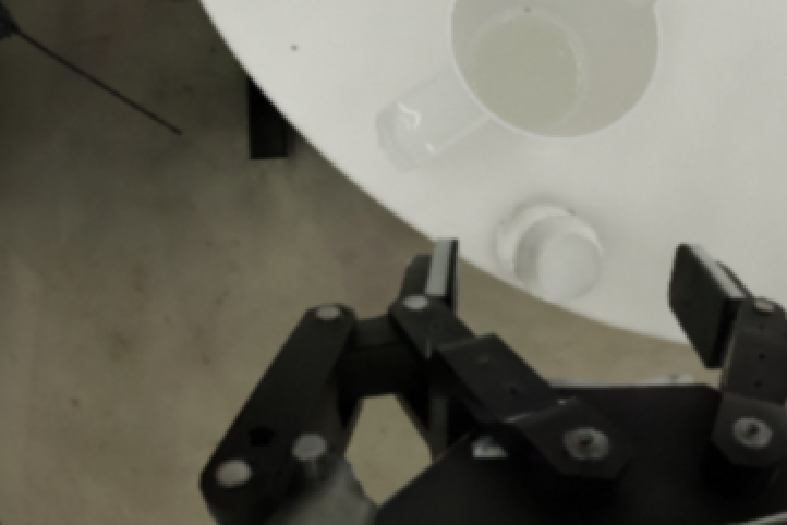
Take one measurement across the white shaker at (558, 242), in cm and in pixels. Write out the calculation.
True size ≈ 3.8 cm
Endpoints: (518, 283), (581, 220)
Size in the image = √((581 − 518)² + (283 − 220)²) = 89 px
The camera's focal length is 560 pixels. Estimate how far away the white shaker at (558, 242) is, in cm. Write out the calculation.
Distance = focal length × true size / size in the image = 560 × 3.8 / 89 = 23.9 cm
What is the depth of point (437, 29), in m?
0.281
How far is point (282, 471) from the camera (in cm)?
7.3
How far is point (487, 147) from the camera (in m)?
0.285
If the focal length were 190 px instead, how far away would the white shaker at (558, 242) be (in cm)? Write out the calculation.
Distance = focal length × true size / size in the image = 190 × 3.8 / 89 = 8.1 cm
